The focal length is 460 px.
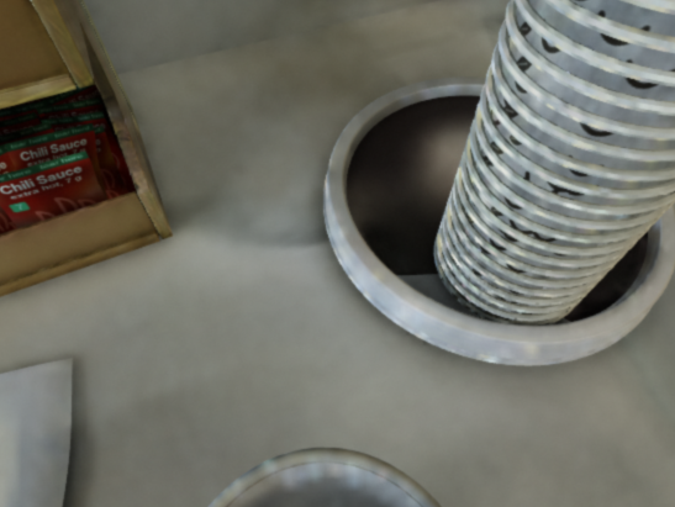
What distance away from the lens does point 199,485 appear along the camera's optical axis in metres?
0.24

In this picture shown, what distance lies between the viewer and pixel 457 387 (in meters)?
0.27

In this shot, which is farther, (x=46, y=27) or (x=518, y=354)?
(x=518, y=354)

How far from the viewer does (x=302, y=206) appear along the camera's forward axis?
0.34m

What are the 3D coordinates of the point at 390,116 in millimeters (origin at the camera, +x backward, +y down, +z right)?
(-356, -109, 41)

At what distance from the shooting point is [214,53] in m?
0.44

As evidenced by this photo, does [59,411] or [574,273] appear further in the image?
[59,411]

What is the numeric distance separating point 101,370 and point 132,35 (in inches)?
11.71

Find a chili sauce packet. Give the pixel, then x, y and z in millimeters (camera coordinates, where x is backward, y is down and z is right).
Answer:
[57,188], at (-267, -40, -167)

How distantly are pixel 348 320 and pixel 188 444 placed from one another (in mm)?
114

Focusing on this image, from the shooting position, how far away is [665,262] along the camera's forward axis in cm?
27.6

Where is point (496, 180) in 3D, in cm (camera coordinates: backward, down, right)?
(-19.3, -3.1, 6.6)

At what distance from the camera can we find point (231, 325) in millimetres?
289

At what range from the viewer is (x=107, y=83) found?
27.5 centimetres

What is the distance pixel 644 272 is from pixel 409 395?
0.515 ft

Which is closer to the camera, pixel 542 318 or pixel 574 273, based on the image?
pixel 574 273

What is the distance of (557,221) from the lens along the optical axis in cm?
18.3

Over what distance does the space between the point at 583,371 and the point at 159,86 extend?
0.40 metres
